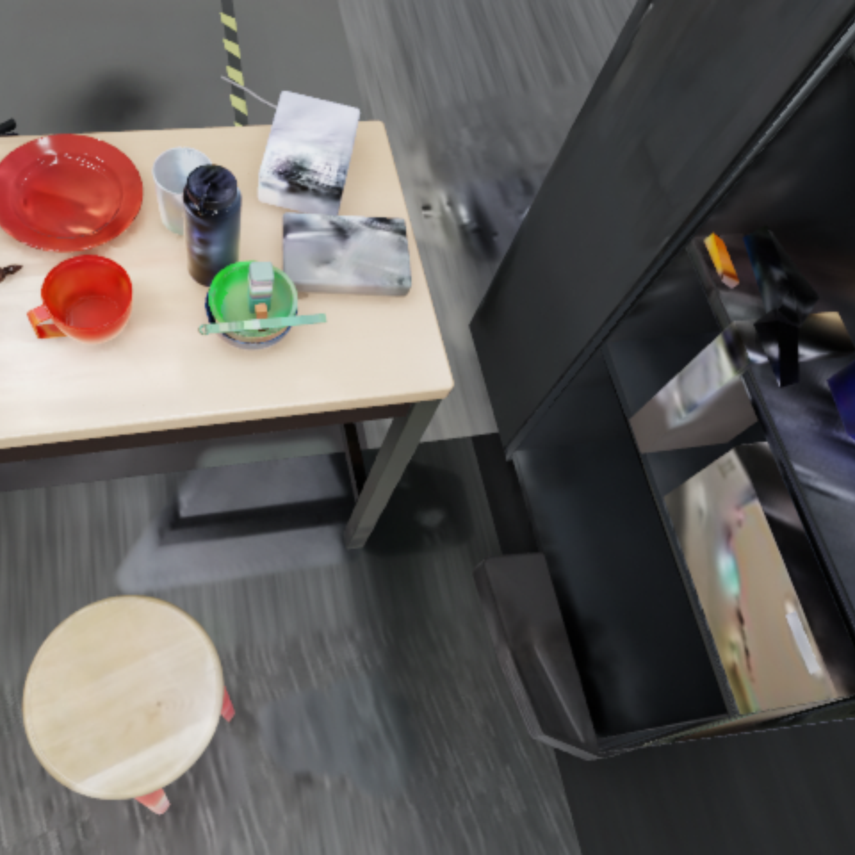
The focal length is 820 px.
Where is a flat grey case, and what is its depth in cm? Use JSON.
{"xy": [341, 253], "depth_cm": 140.6}
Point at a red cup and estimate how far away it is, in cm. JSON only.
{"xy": [88, 289], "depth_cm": 134.2}
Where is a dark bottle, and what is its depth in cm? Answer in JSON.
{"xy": [212, 232], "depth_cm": 124.9}
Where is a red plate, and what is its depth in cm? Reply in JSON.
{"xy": [56, 196], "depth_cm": 141.7}
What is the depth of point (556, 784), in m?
2.063
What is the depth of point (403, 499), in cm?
233.8
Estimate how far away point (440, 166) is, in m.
2.842
